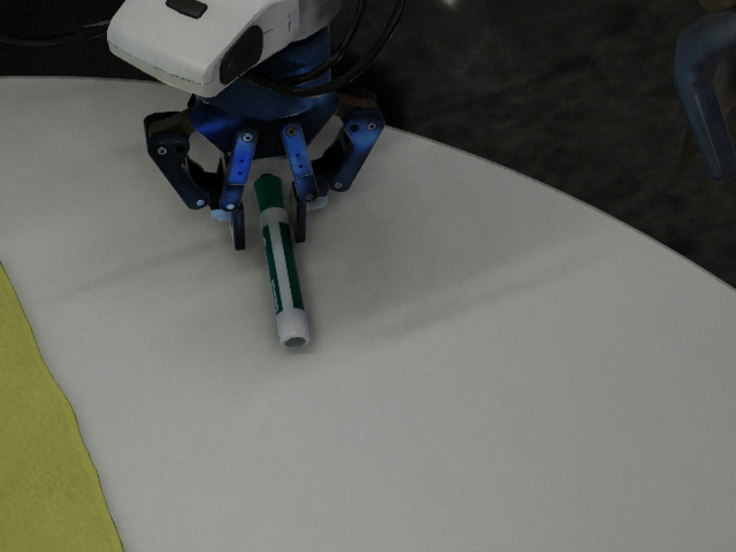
the green marker seen at column 275, row 243 camera range (meters): 0.900
farther from camera (the blue bent bar seen at column 705, row 54 vs the surface at column 375, row 33): surface at column 375, row 33
sensor-to-surface at column 39, row 304 distance (meters): 0.894
the surface at column 307, row 523 depth estimate (meters): 0.827
which nearer the surface at column 492, row 446 or the surface at column 685, row 158: surface at column 492, row 446
viewer distance to the surface at column 566, row 20 (meters): 1.962
distance the surface at column 680, row 59 to the green marker seen at column 275, row 243 (meters): 0.469
